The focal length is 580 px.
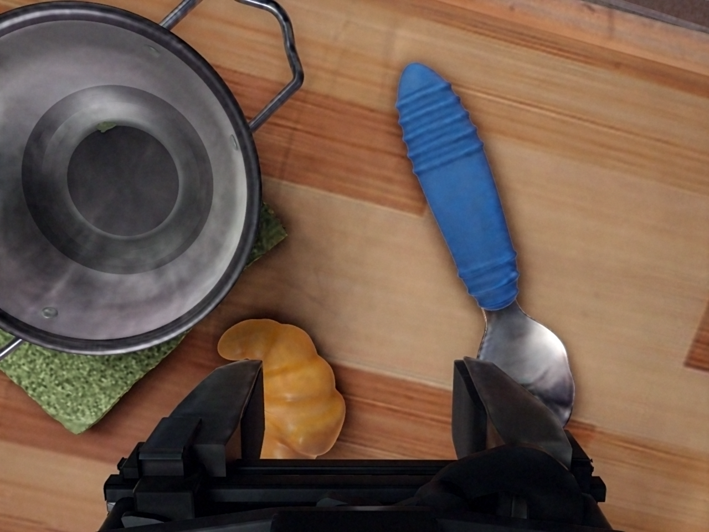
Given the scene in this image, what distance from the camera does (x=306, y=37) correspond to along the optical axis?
0.621 ft

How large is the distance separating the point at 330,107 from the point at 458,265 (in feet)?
0.222

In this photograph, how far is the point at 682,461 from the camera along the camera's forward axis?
226 millimetres

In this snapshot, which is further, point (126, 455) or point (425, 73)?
point (126, 455)

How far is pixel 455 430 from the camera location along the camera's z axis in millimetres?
156

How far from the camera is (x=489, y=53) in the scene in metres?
0.191

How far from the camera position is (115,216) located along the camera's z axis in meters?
0.191

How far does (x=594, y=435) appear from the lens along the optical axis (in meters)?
0.222

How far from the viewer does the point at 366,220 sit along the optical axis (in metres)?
0.203

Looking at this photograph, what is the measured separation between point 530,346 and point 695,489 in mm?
92

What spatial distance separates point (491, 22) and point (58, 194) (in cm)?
15.1

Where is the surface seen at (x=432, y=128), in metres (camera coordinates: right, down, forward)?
(0.024, -0.043, 0.181)

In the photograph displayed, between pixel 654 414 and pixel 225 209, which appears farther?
pixel 654 414

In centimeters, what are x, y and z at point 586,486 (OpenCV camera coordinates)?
(4.6, 4.3, 11.4)

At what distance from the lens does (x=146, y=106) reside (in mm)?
182

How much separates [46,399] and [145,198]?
0.269ft

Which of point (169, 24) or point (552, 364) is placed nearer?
point (169, 24)
